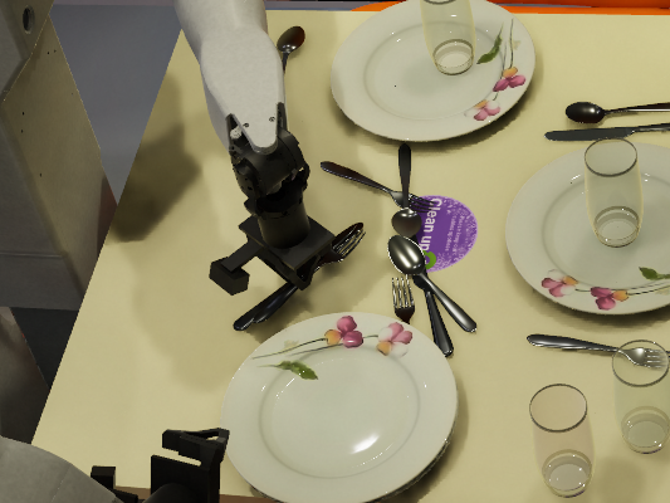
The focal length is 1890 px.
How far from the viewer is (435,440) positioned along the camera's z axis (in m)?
2.097

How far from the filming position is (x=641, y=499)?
204.1cm

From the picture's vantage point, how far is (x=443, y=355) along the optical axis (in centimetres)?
217.2

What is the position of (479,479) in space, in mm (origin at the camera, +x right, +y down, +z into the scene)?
(160, 252, 2093)

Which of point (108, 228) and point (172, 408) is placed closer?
point (172, 408)

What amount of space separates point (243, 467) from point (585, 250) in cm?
49.3

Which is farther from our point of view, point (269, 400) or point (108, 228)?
point (108, 228)

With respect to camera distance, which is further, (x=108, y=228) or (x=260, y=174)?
(x=108, y=228)

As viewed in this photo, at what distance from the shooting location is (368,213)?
7.810 ft

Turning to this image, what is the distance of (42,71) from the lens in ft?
7.505

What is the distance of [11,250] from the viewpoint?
2.385 m

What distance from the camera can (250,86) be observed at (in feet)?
7.013

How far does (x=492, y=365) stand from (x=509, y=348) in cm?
3.0

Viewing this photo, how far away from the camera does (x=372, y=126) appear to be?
8.024ft

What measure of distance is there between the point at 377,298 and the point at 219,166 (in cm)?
32.6

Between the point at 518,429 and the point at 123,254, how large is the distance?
0.584 m

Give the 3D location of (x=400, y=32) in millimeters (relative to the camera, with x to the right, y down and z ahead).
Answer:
(89, -297, 2565)
